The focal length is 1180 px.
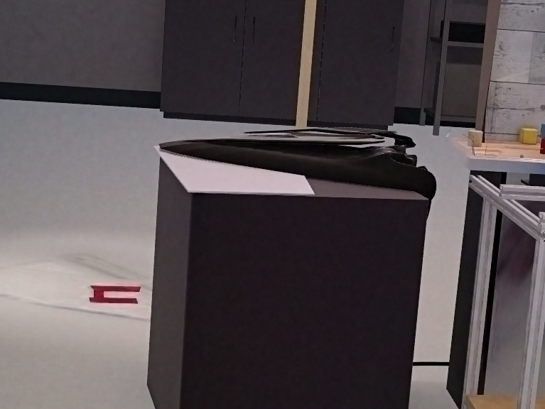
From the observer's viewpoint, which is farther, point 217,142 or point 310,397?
point 217,142

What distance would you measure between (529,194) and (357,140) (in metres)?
0.428

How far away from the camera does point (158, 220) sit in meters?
2.289

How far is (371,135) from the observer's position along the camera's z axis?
87.70 inches

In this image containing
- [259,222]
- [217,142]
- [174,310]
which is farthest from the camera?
[217,142]

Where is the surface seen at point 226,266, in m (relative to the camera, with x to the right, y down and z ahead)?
(-0.076, 0.102, 1.939)

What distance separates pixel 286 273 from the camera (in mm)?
1962

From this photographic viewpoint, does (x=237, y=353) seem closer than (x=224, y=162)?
Yes

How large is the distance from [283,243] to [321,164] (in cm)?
22.8

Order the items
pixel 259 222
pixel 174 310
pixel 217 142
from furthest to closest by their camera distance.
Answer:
pixel 217 142, pixel 174 310, pixel 259 222

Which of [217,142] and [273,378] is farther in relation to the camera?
[217,142]

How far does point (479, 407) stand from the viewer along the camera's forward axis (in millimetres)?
1918

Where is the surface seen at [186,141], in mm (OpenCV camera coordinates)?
(-167, -122, 2285)

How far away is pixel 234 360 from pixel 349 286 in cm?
23.0

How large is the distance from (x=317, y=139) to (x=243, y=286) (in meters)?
0.373

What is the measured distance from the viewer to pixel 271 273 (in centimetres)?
195.7

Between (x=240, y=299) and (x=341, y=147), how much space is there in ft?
1.533

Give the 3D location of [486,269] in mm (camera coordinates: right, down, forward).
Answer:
(353, 107, 1937)

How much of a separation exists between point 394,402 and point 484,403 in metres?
0.178

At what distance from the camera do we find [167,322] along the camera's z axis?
7.057 feet

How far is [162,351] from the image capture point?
220.3 centimetres

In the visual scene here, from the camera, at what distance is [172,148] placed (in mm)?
2257

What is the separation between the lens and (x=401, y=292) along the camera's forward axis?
2.011 metres
